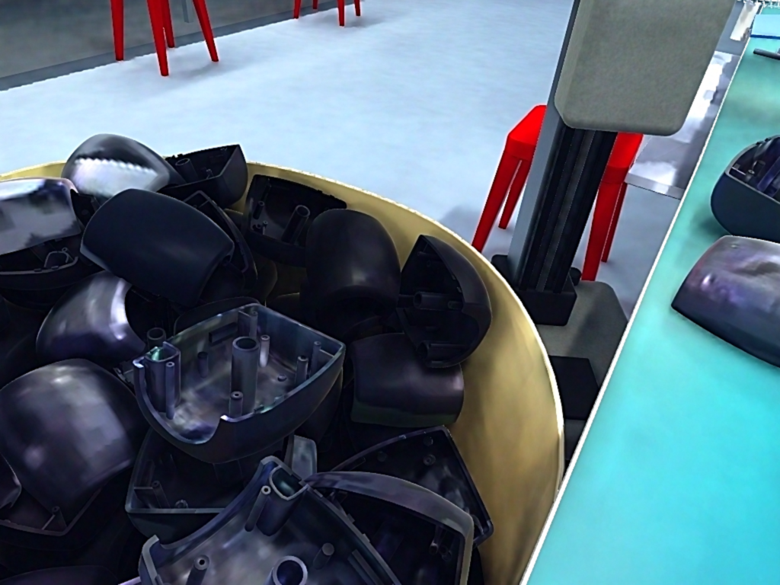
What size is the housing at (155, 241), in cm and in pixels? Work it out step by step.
True size ≈ 12.1 cm
Edge pixels: (96, 212), (213, 271)
Size in pixels = sqrt((213 - 96)^2 + (271 - 212)^2) = 131 px
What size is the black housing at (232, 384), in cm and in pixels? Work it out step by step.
True size ≈ 13.8 cm
Edge pixels: (151, 425), (330, 336)
Size in pixels = sqrt((330 - 151)^2 + (425 - 336)^2) = 200 px
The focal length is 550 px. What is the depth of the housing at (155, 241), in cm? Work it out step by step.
Distance = focal length * true size / size in pixels = 550 * 12.1 / 131 = 50.8 cm
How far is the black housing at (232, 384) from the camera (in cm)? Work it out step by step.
Distance = focal length * true size / size in pixels = 550 * 13.8 / 200 = 38.0 cm
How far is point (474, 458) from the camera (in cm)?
62.5
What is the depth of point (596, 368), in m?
1.06
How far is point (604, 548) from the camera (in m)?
0.27
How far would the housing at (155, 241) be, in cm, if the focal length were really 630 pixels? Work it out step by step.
Distance = focal length * true size / size in pixels = 630 * 12.1 / 131 = 58.2 cm
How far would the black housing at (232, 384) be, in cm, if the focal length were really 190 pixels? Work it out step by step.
Distance = focal length * true size / size in pixels = 190 * 13.8 / 200 = 13.1 cm
